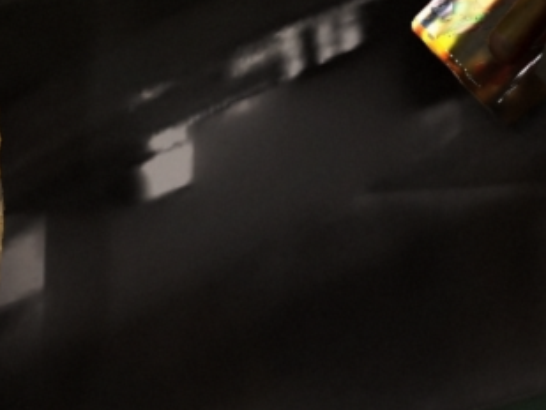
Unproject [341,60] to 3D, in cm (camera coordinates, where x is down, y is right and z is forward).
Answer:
(-3.9, 1.9, 93.8)

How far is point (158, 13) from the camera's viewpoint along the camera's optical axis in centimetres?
98.2

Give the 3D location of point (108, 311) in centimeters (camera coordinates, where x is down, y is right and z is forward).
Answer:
(2.9, -4.4, 93.6)

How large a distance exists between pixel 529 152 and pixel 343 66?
7.1 centimetres

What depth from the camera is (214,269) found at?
924 mm

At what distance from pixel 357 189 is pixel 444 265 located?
40 mm

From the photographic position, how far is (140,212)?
0.948 meters

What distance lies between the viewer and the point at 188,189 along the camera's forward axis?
94.3 cm

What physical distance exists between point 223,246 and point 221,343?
1.19 inches

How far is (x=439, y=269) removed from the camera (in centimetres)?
88.6

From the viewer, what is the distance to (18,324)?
95.1 cm

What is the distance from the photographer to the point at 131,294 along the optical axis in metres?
0.935

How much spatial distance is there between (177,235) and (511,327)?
0.114 metres

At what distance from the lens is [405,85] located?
922 millimetres

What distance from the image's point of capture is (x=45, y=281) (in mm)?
954

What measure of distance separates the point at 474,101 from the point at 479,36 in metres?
0.019

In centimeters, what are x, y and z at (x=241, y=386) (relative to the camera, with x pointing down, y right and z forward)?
(4.7, -0.8, 90.0)

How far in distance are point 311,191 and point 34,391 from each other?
0.307 ft
